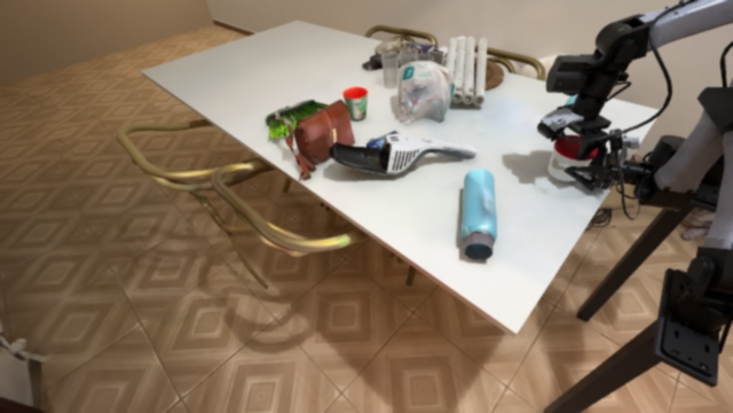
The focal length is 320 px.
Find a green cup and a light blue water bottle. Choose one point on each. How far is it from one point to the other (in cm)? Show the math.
Green cup: at (359, 108), depth ≈ 109.6 cm
Light blue water bottle: at (482, 185), depth ≈ 75.2 cm
Difference in the image plane ≈ 41.5 cm
Depth difference = 109.6 - 75.2 = 34.4 cm
Straight-line distance = √(difference in the image plane² + depth difference²) = √(41.5² + 34.4²) = 53.9 cm
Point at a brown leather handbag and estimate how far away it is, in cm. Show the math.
Position in the image: (317, 130)
Edges: (288, 146), (350, 122)
Apparent size = √((350 - 288)² + (146 - 122)²) = 66 px
Actual size ≈ 20.8 cm
Depth = focal length · actual size / apparent size = 320 · 20.8 / 66 = 100.8 cm
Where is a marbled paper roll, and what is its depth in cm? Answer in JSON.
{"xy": [470, 92], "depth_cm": 110.8}
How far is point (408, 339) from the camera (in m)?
1.319
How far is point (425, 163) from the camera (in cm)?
94.4
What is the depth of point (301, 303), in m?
1.464
